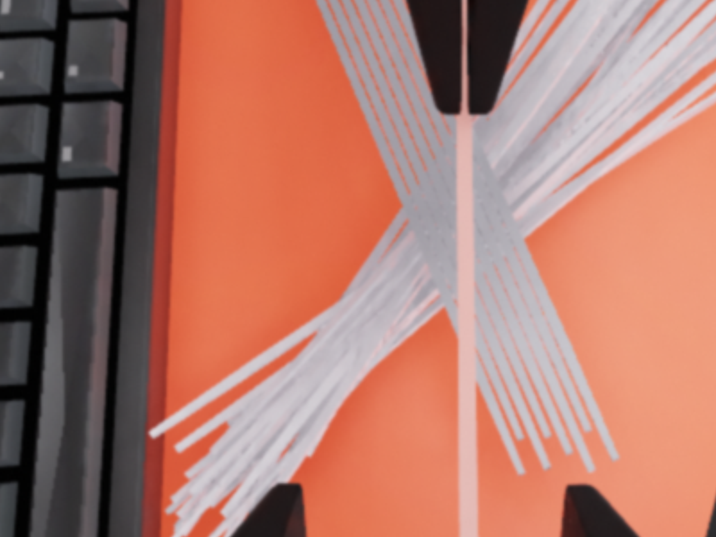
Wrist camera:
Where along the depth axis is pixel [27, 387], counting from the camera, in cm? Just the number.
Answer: 23.0
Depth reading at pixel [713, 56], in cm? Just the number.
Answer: 25.1
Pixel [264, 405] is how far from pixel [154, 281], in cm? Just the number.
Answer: 4.3
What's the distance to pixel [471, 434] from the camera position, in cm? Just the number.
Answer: 12.1
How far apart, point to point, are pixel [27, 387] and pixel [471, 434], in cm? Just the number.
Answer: 14.2
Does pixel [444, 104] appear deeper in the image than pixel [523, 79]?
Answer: no
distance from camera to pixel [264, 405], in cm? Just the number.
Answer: 22.0
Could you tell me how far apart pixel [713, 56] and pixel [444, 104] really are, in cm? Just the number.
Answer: 14.3
